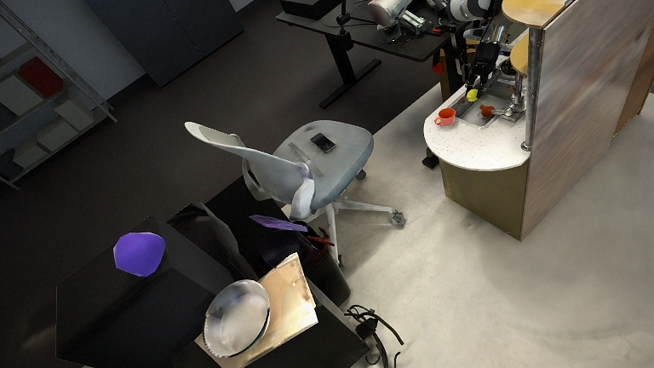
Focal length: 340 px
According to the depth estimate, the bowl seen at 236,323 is 1.0 m from the camera.
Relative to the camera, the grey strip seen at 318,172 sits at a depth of 1.5 m.
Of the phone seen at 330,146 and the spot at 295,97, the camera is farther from the spot at 295,97.
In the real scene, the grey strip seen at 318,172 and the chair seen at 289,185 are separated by 0.2 m, point to point.
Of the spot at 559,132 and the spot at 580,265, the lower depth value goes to the spot at 559,132.
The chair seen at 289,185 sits 1.3 m from the camera.
